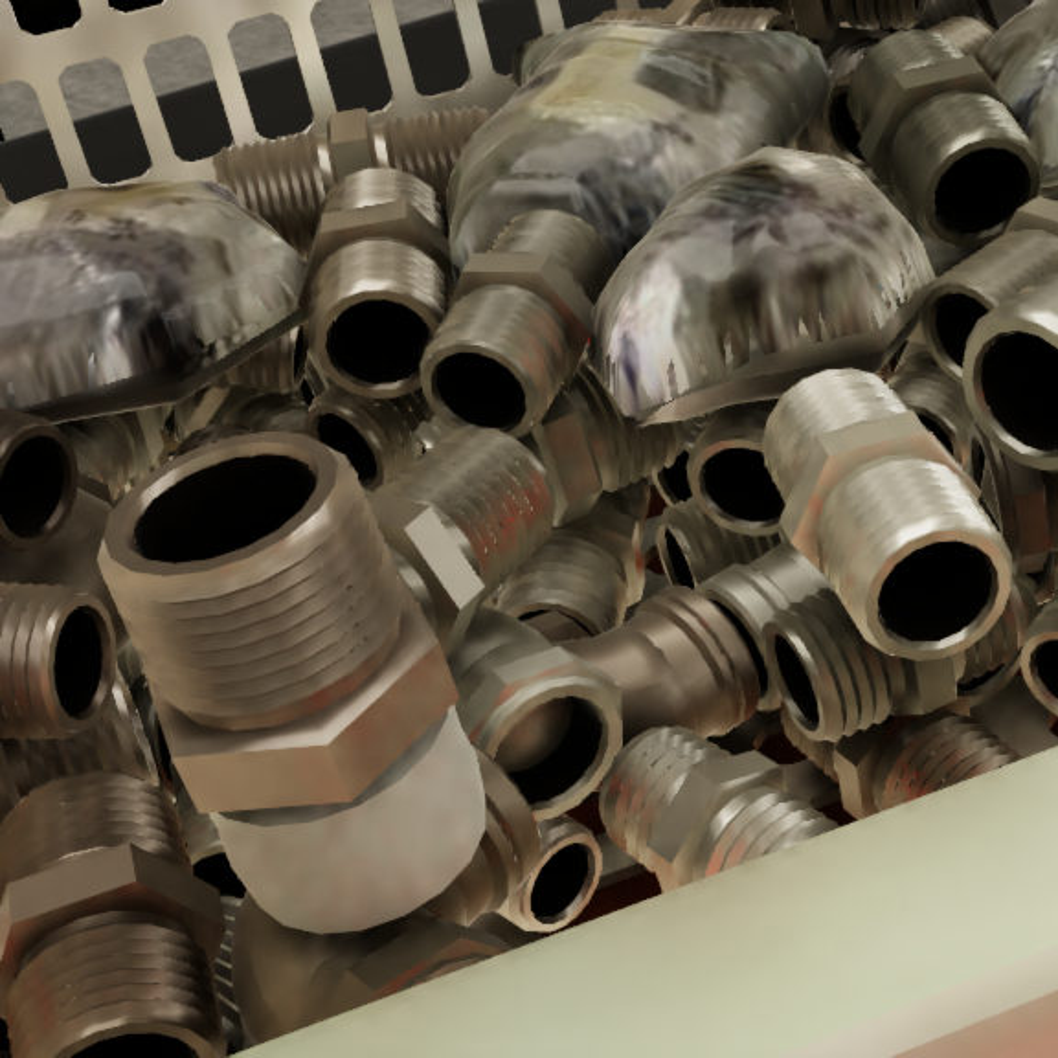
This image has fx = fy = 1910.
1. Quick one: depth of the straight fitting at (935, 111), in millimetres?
289
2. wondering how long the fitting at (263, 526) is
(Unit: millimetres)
50
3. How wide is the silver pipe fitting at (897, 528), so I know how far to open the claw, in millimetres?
21
